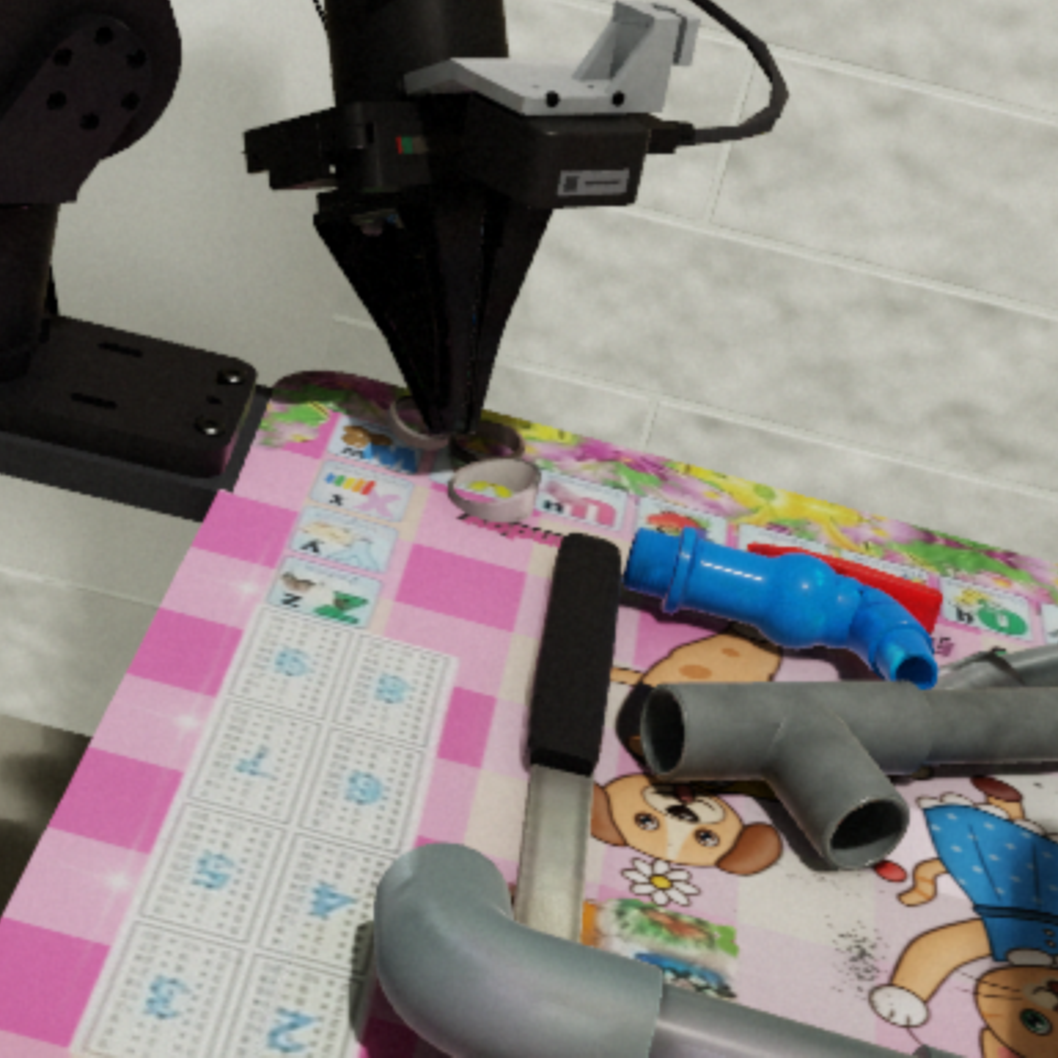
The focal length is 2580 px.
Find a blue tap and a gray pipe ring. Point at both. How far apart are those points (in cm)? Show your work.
Blue tap: at (839, 600), depth ≈ 76.8 cm
Gray pipe ring: at (526, 476), depth ≈ 82.6 cm
Gap across the image ≈ 9.9 cm
Depth gap = 82.6 - 76.8 = 5.8 cm
Straight-line distance = √(gap across the image² + depth gap²) = √(9.9² + 5.8²) = 11.5 cm
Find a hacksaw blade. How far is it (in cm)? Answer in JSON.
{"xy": [564, 798], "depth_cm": 67.6}
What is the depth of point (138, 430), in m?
0.79
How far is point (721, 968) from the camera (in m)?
0.63
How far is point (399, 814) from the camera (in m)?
0.66
